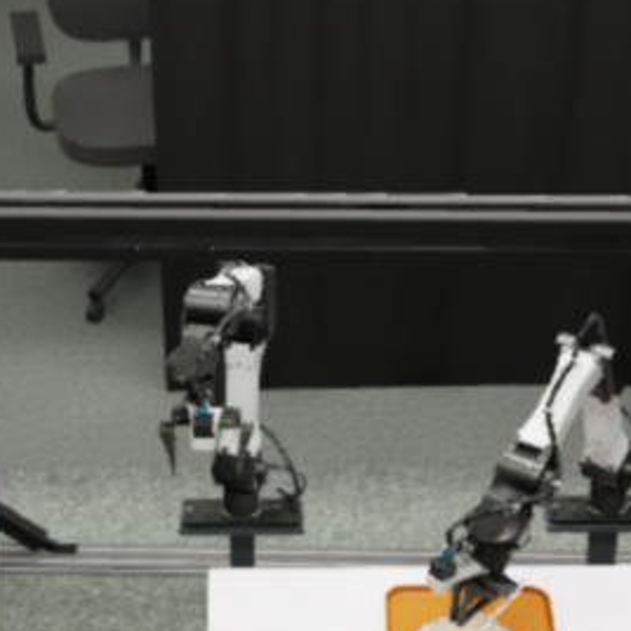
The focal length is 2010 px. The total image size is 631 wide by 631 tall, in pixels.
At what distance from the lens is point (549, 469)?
9.714 ft

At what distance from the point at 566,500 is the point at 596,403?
0.319 m

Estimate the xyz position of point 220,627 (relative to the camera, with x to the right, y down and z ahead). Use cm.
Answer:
(-15.1, 49.4, 316.6)

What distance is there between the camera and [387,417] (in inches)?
188.25

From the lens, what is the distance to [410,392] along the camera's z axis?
15.991 feet

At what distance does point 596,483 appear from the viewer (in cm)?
336.4

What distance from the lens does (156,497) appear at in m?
4.514

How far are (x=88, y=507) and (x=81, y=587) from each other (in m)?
0.277

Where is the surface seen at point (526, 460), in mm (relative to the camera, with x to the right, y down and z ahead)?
(311, 214, 2960)

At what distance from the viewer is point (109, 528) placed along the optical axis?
441.9 centimetres

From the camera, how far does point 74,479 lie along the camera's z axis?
457.2 cm

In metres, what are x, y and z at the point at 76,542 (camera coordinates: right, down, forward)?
(-0.522, 0.496, 4.377)

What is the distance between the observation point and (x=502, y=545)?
2.962m

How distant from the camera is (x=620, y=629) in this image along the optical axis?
3.168 metres
